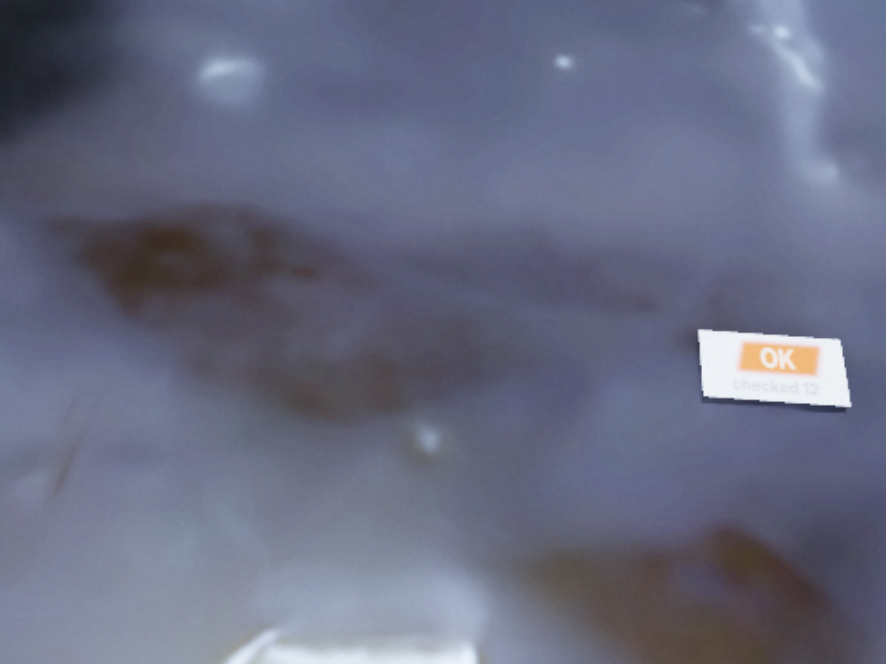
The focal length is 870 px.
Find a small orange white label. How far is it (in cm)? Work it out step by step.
Pixel: (771, 375)
Opposite edges: (701, 363), (845, 373)
Size in pixels = √((845 - 701)² + (373 - 363)²) = 144 px
Real size ≈ 3.9 cm
Distance = focal length × real size / size in pixels = 870 × 3.9 / 144 = 23.6 cm
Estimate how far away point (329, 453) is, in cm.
22.1
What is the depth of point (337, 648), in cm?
19.6
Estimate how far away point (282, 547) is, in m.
0.208
